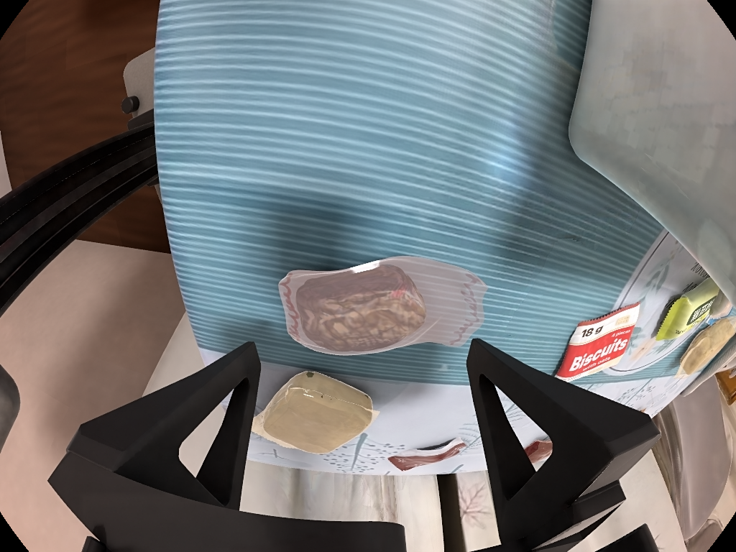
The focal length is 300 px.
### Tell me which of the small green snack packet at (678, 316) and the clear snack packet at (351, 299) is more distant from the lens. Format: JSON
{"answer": "small green snack packet"}

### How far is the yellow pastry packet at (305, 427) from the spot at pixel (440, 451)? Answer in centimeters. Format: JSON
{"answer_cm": 15.7}

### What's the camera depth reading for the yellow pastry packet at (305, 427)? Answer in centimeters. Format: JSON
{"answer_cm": 17.5}

